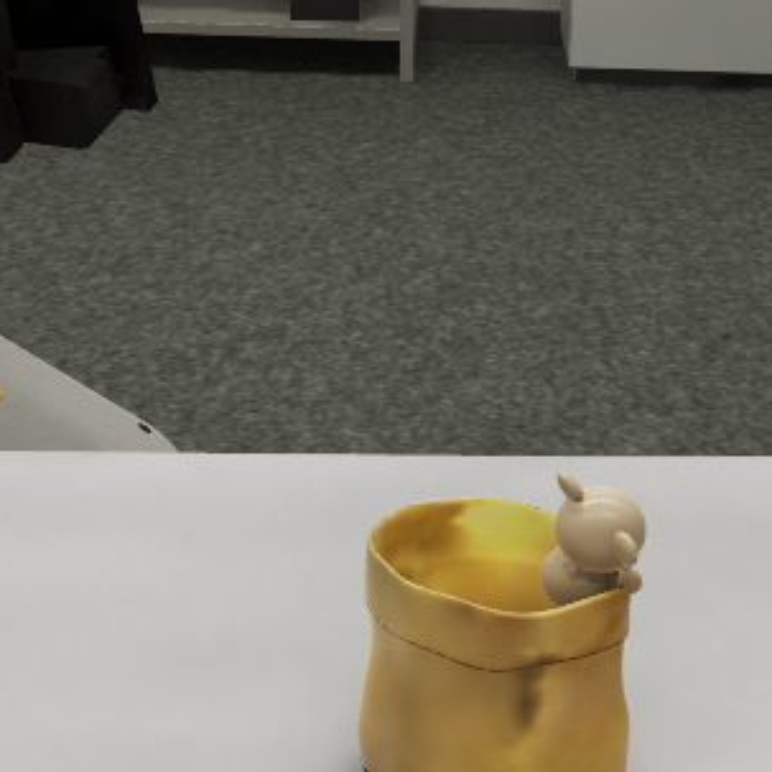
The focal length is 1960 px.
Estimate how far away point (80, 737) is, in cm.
61.5
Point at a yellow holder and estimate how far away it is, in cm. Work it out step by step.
Position in the image: (543, 622)
Opposite edges: (369, 648), (621, 668)
Span in the image = sqrt((621 - 369)^2 + (668 - 648)^2) = 253 px
True span ≈ 7.6 cm
Depth = focal length * true span / span in the image = 1960 * 7.6 / 253 = 58.9 cm
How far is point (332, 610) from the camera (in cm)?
70.0
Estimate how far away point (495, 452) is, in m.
2.396
